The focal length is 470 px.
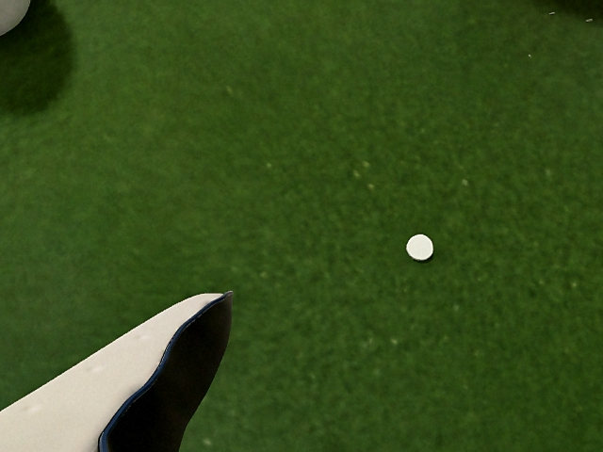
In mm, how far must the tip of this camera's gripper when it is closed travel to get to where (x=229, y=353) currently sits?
54

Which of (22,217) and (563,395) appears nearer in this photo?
(563,395)

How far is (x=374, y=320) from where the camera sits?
0.143 metres

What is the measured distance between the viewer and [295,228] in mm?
152

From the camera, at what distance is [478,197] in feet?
0.489

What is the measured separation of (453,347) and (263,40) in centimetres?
12.2

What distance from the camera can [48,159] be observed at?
16.5cm

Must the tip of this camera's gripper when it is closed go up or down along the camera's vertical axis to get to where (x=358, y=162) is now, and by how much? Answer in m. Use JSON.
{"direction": "up", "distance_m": 0.038}

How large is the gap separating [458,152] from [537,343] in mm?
63

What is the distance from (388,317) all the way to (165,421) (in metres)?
0.091

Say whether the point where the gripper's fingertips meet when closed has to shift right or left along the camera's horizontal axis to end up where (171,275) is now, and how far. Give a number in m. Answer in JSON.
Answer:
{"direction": "left", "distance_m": 0.042}

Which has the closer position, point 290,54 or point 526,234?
point 526,234

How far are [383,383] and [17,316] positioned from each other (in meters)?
0.120

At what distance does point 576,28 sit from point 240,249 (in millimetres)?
135

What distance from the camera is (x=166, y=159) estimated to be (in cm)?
16.1

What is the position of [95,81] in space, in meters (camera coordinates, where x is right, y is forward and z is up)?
(-0.075, 0.171, 0.053)

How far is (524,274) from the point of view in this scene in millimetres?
142

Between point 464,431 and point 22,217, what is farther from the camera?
point 22,217

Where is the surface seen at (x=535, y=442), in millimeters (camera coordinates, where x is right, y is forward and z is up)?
(66, 132, -61)

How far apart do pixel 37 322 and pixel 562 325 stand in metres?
0.163

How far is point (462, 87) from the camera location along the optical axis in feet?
0.518

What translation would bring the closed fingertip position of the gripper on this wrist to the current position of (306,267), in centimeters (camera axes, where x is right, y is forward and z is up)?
(0.2, 4.8, 0.4)

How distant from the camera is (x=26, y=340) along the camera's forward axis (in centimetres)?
15.1

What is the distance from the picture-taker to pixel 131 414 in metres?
0.056

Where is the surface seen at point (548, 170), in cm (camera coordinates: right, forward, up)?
(7.9, 14.9, 1.8)
